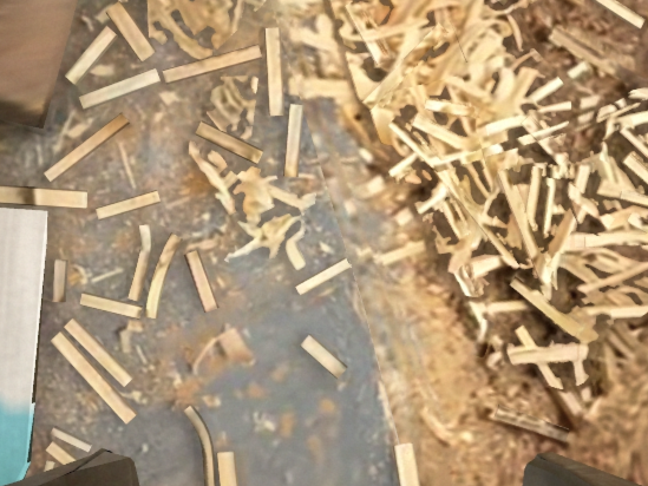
(1) Depth difference? the spot at <223, 31> vs. the spot at <108, 466>.
Solution: 10 inches
(2) how far away is the spot at <17, 323> from the camera in this shot
Solution: 15 inches
(3) Of the spot at <26, 43> and the spot at <471, 125>, is the latter farther from the camera?
Solution: Yes
(4) How far back from the lens is the spot at <51, 178>?
Solution: 15 inches
(5) What distance is there between the spot at <17, 323> and the spot at <223, 31>?
Solution: 6 inches
(6) how far away is the spot at <406, 87> from the camera in this shot
Solution: 16 inches
